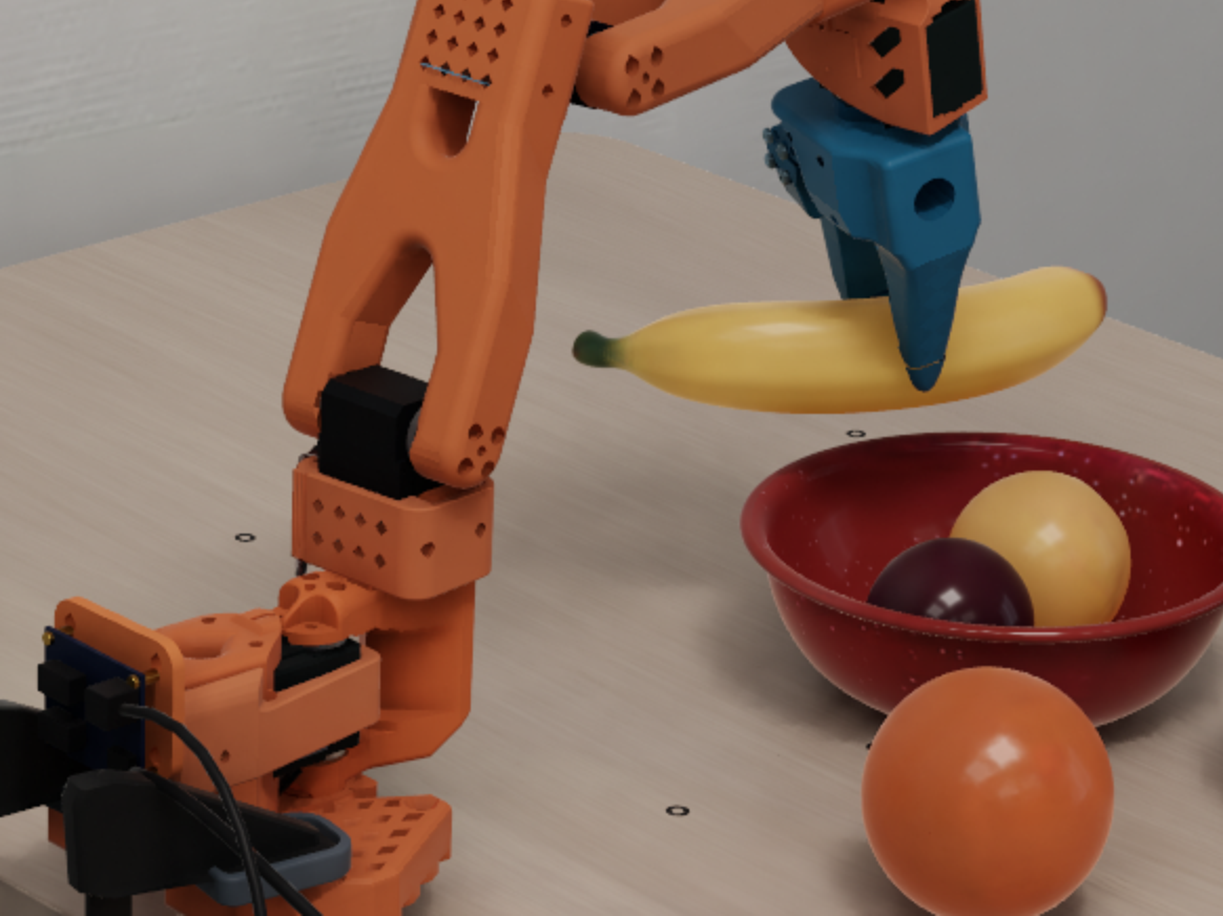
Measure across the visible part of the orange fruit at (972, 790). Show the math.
Actual size ≈ 7.1 cm
Endpoints: (861, 790), (1113, 790)
Size in pixels = 1113 - 861 = 252 px
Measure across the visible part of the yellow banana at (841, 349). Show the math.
Actual size ≈ 3.6 cm
Endpoints: (836, 300), (849, 413)
Size in pixels = sqrt((849 - 836)^2 + (413 - 300)^2) = 114 px
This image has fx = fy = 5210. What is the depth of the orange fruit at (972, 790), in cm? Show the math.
Distance = focal length * actual size / size in pixels = 5210 * 7.1 / 252 = 146.8 cm
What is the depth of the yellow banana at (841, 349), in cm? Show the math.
Distance = focal length * actual size / size in pixels = 5210 * 3.6 / 114 = 164.5 cm
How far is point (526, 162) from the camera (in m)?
1.45
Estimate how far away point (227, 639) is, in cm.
144.2
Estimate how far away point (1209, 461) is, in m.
1.84
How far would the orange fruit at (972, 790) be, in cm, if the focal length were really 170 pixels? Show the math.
Distance = focal length * actual size / size in pixels = 170 * 7.1 / 252 = 4.8 cm
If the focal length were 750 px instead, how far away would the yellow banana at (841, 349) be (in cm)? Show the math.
Distance = focal length * actual size / size in pixels = 750 * 3.6 / 114 = 23.7 cm
